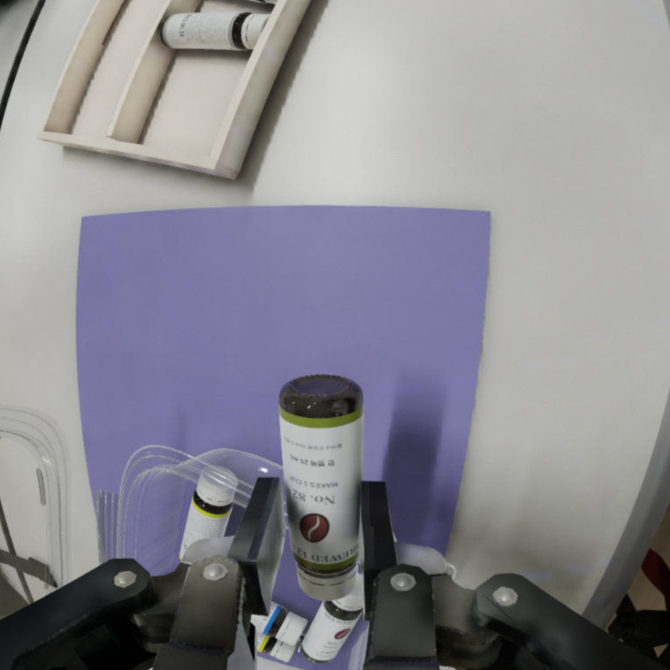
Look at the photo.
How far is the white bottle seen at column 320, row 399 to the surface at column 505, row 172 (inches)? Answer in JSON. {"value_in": 5.6}
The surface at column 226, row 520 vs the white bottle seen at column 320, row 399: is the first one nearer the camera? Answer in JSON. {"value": false}
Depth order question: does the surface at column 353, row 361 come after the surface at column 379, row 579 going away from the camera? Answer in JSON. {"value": true}
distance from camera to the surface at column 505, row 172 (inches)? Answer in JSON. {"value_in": 6.6}
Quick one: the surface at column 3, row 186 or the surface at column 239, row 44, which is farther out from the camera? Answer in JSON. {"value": "surface at column 3, row 186"}
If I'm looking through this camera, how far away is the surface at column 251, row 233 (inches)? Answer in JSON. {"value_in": 7.9}
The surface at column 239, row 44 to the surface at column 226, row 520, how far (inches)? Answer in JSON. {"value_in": 10.5}
